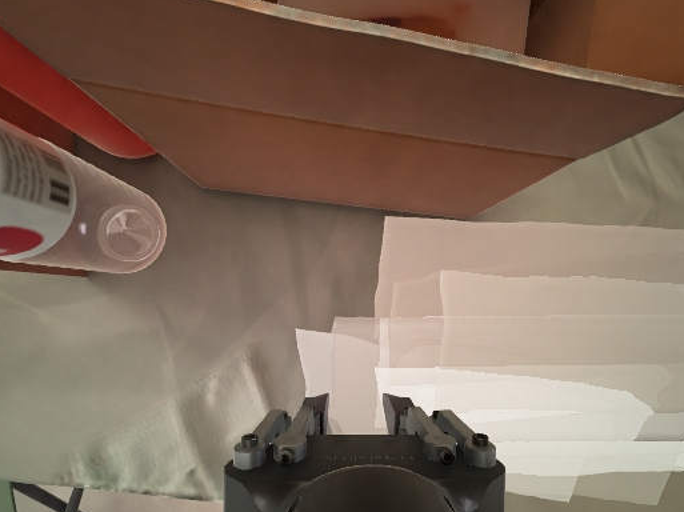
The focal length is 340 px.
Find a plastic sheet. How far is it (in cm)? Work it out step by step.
Pixel: (551, 331)
Opposite edges: (596, 386), (603, 277)
Apparent size = √((603 − 596)² + (386 − 277)²) = 109 px
Physical size ≈ 8.6 cm
Depth = focal length × physical size / apparent size = 340 × 8.6 / 109 = 26.8 cm
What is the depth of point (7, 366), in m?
0.266
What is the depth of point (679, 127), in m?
0.291
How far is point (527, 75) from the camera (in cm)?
9.0
